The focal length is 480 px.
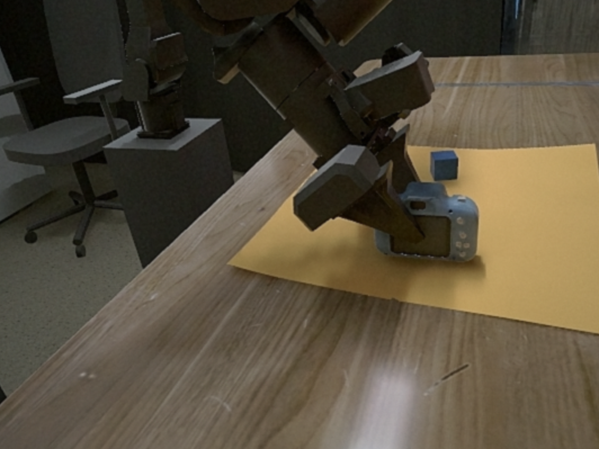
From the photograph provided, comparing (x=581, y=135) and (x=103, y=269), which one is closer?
(x=581, y=135)

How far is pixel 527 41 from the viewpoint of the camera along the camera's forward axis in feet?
6.54

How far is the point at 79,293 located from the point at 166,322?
176.2 cm

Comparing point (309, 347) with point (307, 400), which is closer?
point (307, 400)

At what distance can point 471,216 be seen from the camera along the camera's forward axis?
0.37m

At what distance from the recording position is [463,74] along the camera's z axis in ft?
2.92

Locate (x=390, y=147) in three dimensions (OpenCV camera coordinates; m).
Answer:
(0.079, -0.067, 0.420)

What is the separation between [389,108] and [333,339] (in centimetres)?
17.1

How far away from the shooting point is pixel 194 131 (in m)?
0.79

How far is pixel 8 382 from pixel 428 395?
167.3 cm

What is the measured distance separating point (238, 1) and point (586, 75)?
716 mm

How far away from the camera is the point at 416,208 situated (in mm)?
379

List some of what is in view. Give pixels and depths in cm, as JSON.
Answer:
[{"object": "blue block", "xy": [449, 167], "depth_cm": 51.4}]

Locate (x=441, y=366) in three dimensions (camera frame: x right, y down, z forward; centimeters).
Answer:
(9.0, 9.0, 30.7)

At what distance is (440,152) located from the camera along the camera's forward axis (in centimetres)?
52.7

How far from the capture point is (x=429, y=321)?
0.34 meters

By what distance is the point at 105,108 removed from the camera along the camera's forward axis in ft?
6.63

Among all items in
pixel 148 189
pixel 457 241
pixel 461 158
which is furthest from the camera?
pixel 148 189
